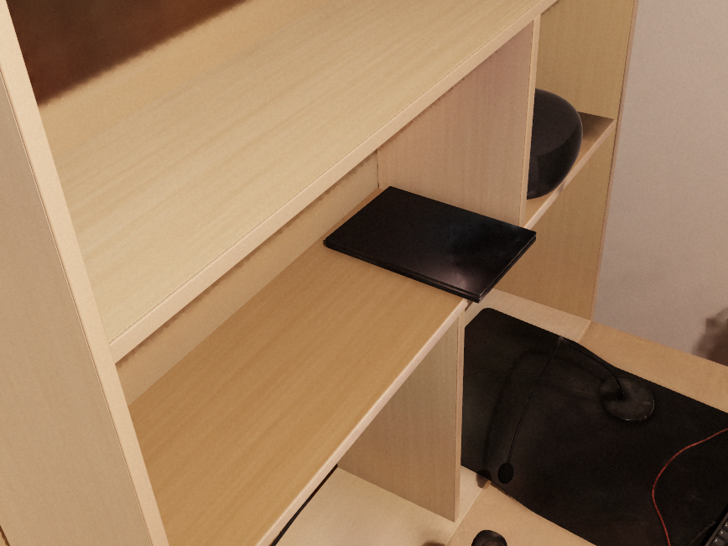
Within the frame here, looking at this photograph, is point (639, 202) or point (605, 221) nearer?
point (605, 221)

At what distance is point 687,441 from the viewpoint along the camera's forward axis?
156.6 cm

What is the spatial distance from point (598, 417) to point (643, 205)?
61.5cm

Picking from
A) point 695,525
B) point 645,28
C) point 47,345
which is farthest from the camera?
point 645,28

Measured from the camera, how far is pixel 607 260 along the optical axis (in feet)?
7.057

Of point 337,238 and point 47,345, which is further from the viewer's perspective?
point 337,238

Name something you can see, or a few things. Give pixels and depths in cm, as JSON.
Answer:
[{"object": "black microphone stand", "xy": [637, 395], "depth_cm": 163.8}]

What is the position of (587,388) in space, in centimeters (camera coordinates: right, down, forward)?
(42.9, 22.2, 167.3)

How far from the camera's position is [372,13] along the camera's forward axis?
1.080 m

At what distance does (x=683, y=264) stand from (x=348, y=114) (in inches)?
55.60

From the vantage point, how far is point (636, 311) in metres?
2.187

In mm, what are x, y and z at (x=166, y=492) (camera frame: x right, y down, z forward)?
(-207, 230, 909)

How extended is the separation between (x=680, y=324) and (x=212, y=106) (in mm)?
1581

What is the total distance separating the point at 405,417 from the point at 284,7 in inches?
25.01

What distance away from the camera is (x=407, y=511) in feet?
4.736

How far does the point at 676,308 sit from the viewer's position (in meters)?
2.117

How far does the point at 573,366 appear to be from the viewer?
5.593 feet

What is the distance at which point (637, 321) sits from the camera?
7.224 feet
